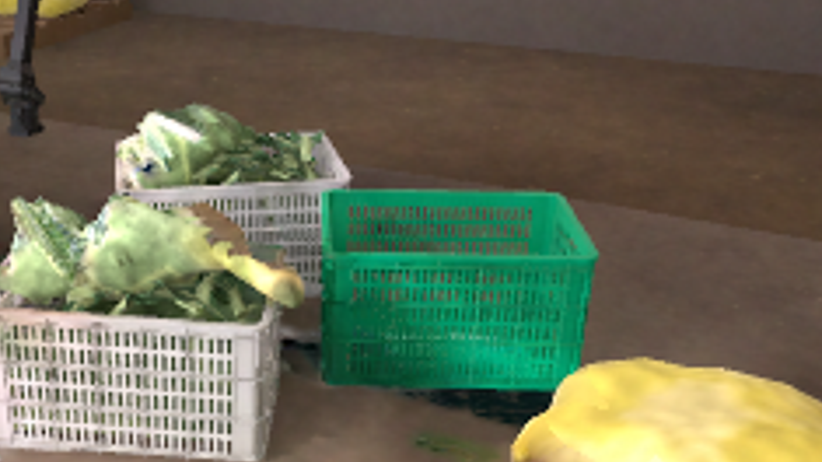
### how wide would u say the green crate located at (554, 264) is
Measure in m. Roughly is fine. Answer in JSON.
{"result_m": 0.5}

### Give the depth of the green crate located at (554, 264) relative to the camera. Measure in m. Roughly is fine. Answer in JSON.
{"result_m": 1.9}

